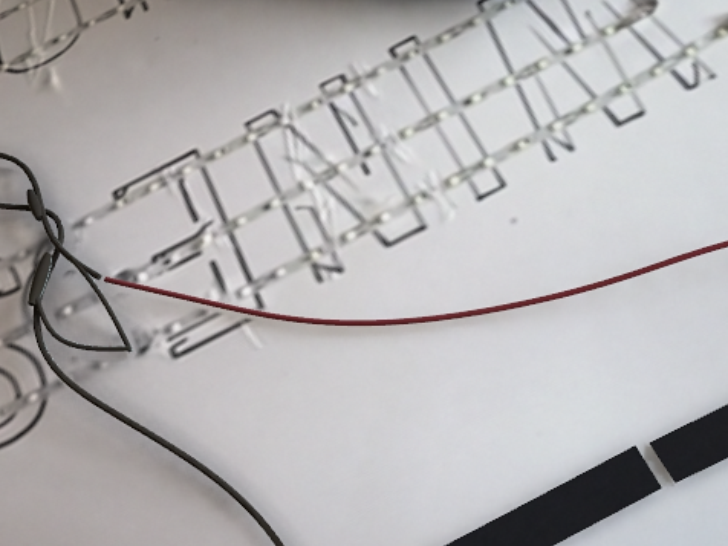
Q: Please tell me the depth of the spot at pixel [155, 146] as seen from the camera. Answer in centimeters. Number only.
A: 52.5
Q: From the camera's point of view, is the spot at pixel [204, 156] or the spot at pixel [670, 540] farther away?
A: spot at pixel [204, 156]
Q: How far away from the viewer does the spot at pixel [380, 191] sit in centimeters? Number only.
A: 47.9
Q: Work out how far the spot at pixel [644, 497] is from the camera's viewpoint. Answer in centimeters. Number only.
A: 38.7
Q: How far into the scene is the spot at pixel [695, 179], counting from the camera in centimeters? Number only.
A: 44.2
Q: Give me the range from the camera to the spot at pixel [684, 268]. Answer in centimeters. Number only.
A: 42.5
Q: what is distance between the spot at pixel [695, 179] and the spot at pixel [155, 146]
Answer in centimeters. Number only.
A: 25.8
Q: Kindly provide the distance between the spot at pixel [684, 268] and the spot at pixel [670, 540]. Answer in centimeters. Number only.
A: 11.1
